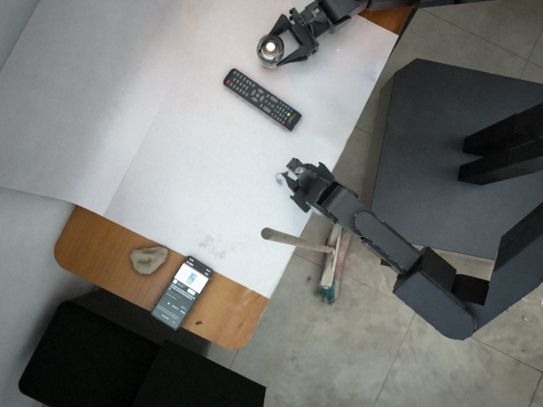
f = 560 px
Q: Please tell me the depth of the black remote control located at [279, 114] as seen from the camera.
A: About 1.29 m
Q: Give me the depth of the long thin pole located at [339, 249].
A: About 1.98 m
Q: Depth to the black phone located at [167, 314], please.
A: About 1.26 m
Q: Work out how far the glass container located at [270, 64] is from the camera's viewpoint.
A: About 1.25 m
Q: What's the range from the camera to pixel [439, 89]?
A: About 1.82 m
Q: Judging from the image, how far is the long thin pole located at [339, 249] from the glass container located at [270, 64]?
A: About 0.91 m
